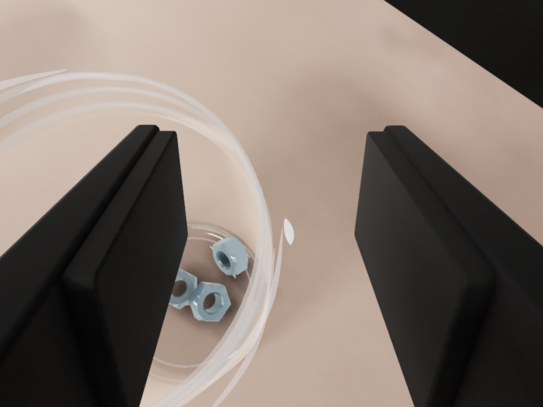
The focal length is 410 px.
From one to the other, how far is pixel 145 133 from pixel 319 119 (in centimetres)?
19.7

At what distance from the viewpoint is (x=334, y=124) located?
0.830 feet

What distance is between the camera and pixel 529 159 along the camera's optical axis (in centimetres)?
24.8

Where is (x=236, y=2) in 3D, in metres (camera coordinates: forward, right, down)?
(0.282, -0.024, -0.138)

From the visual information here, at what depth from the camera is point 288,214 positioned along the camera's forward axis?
9.20 inches

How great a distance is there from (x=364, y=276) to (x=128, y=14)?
0.229 meters

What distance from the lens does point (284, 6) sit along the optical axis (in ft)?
0.925

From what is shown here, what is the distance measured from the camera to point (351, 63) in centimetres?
26.8

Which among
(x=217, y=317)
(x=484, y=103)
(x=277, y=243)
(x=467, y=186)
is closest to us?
(x=467, y=186)

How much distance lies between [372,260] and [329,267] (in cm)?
15.8

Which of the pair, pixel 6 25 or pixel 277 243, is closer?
pixel 277 243

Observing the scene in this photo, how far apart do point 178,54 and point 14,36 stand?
0.355ft

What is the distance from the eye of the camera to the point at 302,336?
8.36 inches

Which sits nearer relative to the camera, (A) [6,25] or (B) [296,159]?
(B) [296,159]

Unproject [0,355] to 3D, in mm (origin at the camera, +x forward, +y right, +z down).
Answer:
(29, -19, 11)

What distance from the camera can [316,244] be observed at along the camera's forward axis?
22.8 centimetres

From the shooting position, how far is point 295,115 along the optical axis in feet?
0.834
